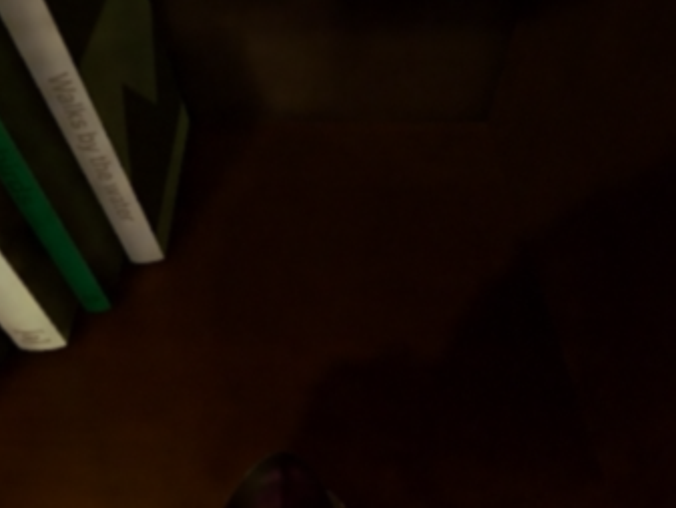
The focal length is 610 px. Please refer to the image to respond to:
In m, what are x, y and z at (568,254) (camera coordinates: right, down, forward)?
(0.097, 0.001, 0.271)

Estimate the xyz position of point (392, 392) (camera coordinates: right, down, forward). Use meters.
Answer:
(0.022, 0.059, 0.257)

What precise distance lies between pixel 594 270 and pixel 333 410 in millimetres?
117

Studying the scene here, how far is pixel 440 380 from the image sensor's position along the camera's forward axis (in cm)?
26.2

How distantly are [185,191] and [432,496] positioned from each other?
0.202 meters

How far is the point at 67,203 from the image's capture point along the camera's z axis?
238mm

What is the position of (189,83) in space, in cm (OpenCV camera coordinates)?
(-8.8, -9.9, 35.1)

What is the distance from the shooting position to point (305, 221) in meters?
0.321

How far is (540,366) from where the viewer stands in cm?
27.0

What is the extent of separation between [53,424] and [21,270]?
65 mm

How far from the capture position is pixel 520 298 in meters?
0.295

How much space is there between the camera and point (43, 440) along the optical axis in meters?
0.231

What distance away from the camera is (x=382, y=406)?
0.252 m

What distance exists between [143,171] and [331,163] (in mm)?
116

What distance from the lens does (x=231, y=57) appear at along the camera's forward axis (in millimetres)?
341

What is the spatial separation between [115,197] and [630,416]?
22.0cm

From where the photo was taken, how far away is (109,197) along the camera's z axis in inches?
10.25

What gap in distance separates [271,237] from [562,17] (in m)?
0.166
